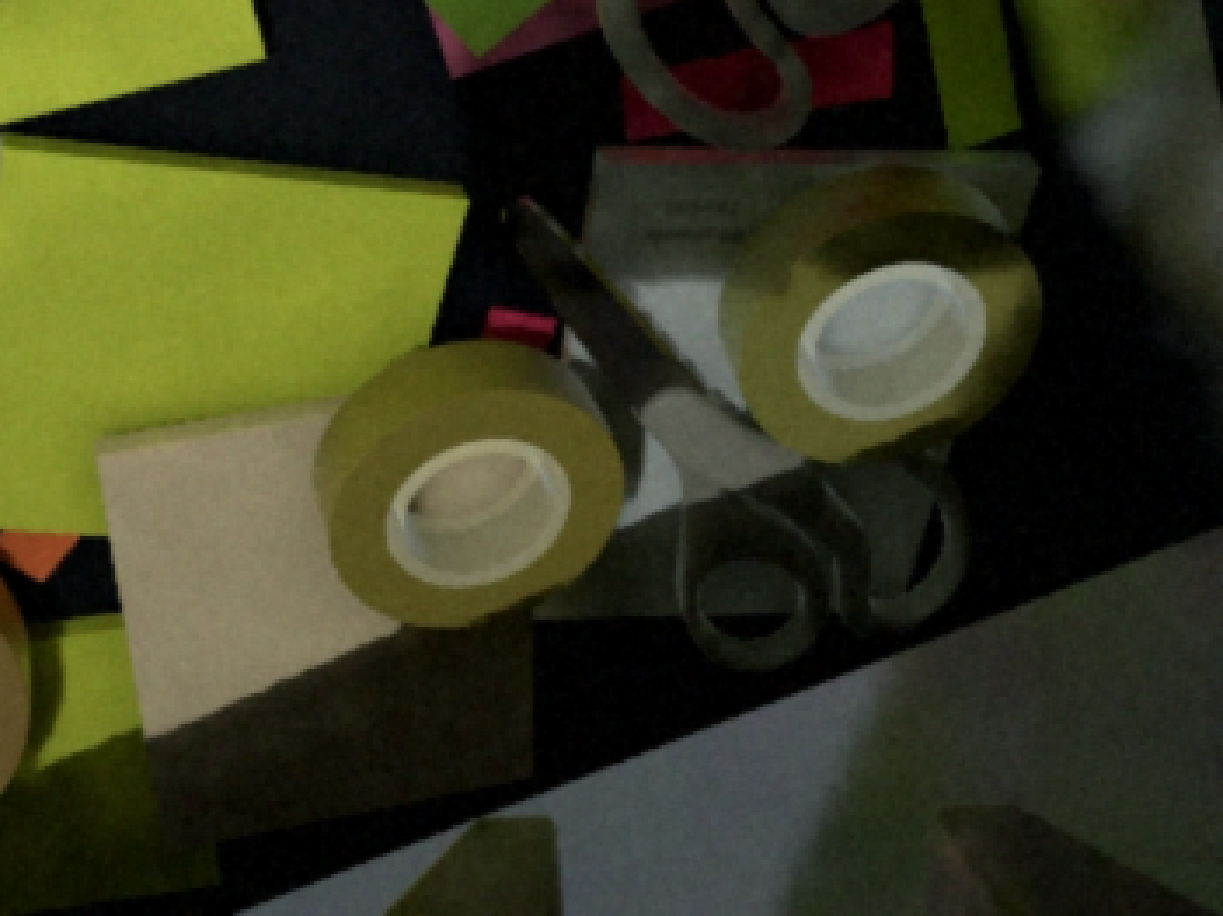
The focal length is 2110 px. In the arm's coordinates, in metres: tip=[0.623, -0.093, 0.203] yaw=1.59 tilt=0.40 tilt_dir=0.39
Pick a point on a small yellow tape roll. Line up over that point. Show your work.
Small yellow tape roll: pixel (803, 238)
Going straight down, the gripper lands: above the picture
Error right in the picture ~ 0.072 m
Error up in the picture ~ -0.110 m
Picture right, in the arm's axes = (cos(yaw), sin(yaw)) = (cos(1.59), sin(1.59)) = (-0.019, 1.000)
Picture up, in the arm's axes = (-sin(yaw), cos(yaw)) = (-1.000, -0.019)
Move = error right * picture right + error up * picture up = 0.072 * (-0.019, 1.000) + (-0.110) * (-1.000, -0.019) = (0.109, 0.074) m
New position = tip + move = (0.623, -0.093) + (0.109, 0.074) = (0.732, -0.019) m
Length of the move = sqrt(0.109**2 + 0.074**2) = 0.132 m
Lined up before the move (within 0.02 m)? 0.132 >= 0.02, so no
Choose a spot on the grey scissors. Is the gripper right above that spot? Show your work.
Grey scissors: pixel (681, 409)
Going straight down, the gripper lands: above the picture
Error right in the picture ~ 0.052 m
Error up in the picture ~ -0.146 m
Picture right, in the arm's axes = (cos(yaw), sin(yaw)) = (cos(1.59), sin(1.59)) = (-0.019, 1.000)
Picture up, in the arm's axes = (-sin(yaw), cos(yaw)) = (-1.000, -0.019)
Move = error right * picture right + error up * picture up = 0.052 * (-0.019, 1.000) + (-0.146) * (-1.000, -0.019) = (0.145, 0.055) m
New position = tip + move = (0.623, -0.093) + (0.145, 0.055) = (0.768, -0.038) m
Length of the move = sqrt(0.145**2 + 0.055**2) = 0.155 m
Lined up (within 0.02 m)? 0.155 >= 0.02, so no
